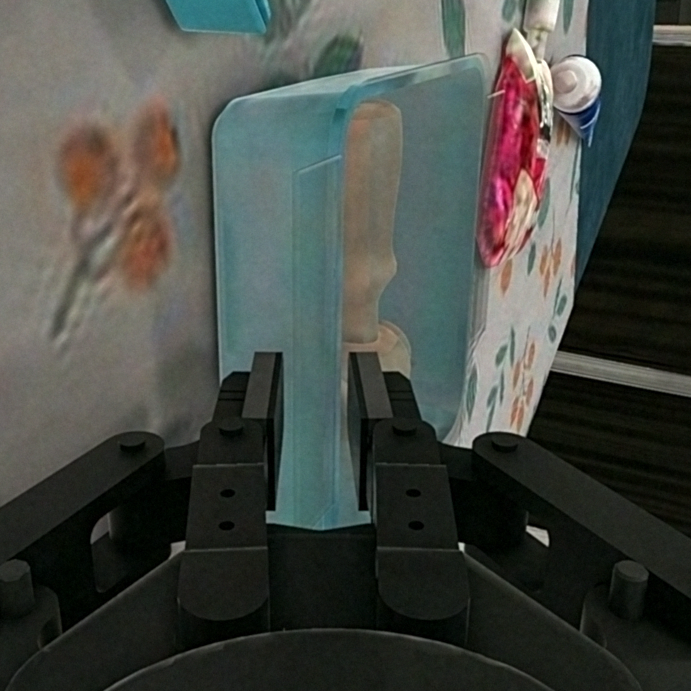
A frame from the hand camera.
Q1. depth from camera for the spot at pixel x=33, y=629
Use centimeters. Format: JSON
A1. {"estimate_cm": 13.2}

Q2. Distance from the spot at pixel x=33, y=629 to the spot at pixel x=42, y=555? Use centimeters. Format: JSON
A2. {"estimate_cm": 1.3}

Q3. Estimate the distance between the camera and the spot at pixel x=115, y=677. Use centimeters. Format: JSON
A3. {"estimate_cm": 11.5}

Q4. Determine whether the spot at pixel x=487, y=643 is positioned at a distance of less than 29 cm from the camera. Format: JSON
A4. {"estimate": true}

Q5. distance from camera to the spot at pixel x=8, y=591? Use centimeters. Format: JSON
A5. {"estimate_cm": 13.2}

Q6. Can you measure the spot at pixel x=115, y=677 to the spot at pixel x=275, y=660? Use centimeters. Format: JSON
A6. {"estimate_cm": 4.2}

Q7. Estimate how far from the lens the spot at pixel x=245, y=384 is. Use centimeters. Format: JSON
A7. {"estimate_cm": 20.4}

